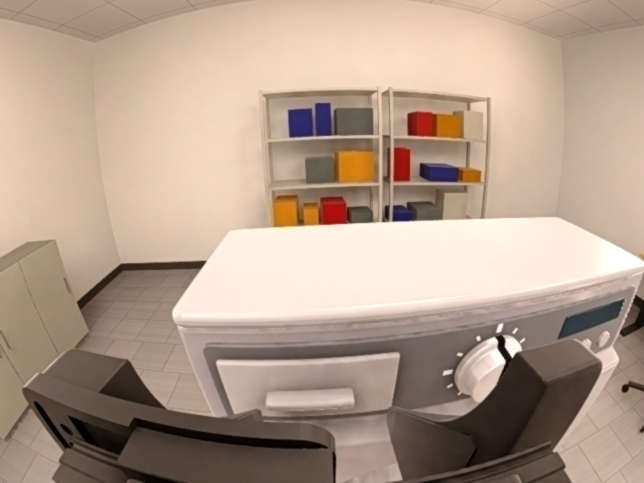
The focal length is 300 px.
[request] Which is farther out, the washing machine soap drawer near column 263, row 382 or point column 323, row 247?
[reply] Point column 323, row 247
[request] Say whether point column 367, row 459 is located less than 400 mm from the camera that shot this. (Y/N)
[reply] Y
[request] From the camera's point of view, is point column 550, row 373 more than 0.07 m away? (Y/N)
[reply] N
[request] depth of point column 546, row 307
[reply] Roughly 148 mm
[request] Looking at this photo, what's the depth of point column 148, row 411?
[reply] Roughly 34 mm
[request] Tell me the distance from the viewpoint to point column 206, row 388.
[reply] Roughly 157 mm
